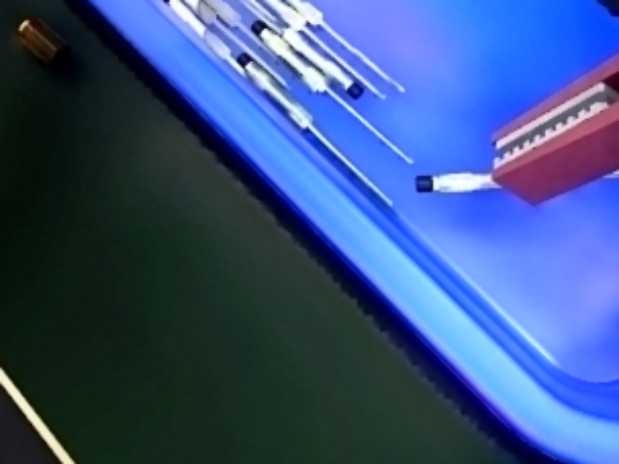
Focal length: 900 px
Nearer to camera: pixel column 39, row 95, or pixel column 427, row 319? pixel column 427, row 319
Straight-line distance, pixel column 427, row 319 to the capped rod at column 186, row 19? 0.164 meters
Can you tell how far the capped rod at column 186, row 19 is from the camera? 0.380 meters
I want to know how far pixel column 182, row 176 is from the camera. 0.375 meters
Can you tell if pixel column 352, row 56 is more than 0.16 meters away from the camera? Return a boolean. true
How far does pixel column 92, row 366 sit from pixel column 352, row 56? 0.166 meters
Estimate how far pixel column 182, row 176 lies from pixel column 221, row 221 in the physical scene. 0.026 meters
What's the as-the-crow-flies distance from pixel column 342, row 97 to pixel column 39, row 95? 0.134 meters
